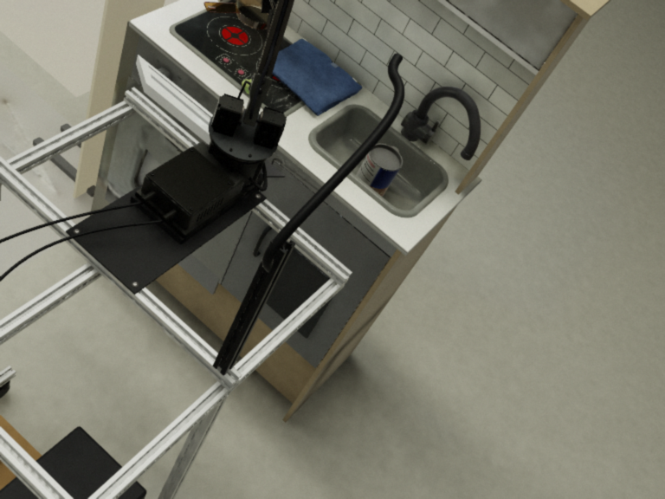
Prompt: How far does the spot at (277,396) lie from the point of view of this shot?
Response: Roughly 191 centimeters

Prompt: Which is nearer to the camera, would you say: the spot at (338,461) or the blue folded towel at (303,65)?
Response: The blue folded towel at (303,65)

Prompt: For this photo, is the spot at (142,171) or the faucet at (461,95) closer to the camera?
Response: The faucet at (461,95)

